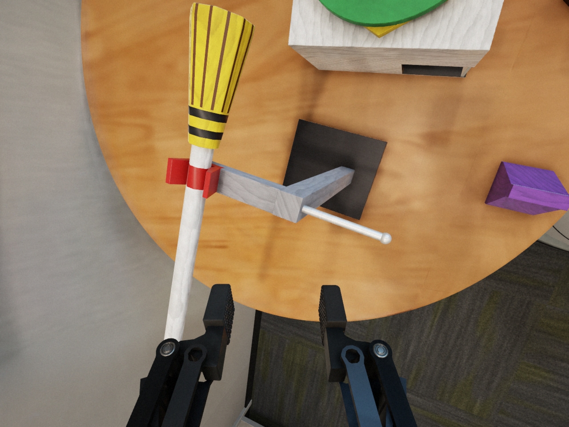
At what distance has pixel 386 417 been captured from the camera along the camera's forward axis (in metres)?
0.086

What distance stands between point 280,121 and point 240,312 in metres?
0.981

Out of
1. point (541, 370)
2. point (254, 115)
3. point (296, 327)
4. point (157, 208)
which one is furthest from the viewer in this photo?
point (296, 327)

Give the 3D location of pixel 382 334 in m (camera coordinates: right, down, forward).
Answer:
(0.390, 0.478, 1.158)

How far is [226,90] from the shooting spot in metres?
0.139

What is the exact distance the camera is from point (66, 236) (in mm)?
457

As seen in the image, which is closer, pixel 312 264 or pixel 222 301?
pixel 222 301

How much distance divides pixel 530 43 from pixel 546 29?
0.50 inches

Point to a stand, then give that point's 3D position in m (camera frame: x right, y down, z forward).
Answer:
[325, 157], at (0.042, -0.057, 0.296)

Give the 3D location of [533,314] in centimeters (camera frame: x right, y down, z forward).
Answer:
(80.6, 32.7, 94.6)

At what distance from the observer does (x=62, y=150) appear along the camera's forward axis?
1.390 ft

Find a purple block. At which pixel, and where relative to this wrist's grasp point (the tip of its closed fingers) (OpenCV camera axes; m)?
[519,185], offset (0.174, -0.059, 0.087)

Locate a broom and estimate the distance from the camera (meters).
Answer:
(222, 33), 0.126 meters

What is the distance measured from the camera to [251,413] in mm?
1536

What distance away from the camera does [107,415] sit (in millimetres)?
623

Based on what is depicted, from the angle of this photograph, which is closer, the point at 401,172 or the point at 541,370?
the point at 401,172

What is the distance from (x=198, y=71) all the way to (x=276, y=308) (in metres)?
0.307

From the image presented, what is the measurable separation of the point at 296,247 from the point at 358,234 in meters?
0.074

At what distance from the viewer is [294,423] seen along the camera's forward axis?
4.720 ft

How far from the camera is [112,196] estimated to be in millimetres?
515
